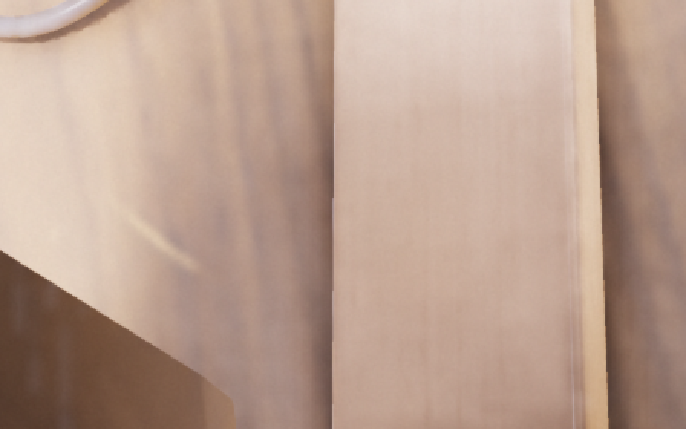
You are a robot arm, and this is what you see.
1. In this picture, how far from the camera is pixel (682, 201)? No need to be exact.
It's 13 centimeters away.
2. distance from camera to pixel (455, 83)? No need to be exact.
I'd estimate 13 centimeters.
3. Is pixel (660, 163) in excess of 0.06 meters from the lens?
Yep.
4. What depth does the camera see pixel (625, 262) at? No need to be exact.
I'd say 13 centimeters.
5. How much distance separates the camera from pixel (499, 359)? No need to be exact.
About 12 centimeters from the camera.
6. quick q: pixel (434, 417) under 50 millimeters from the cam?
Nope.
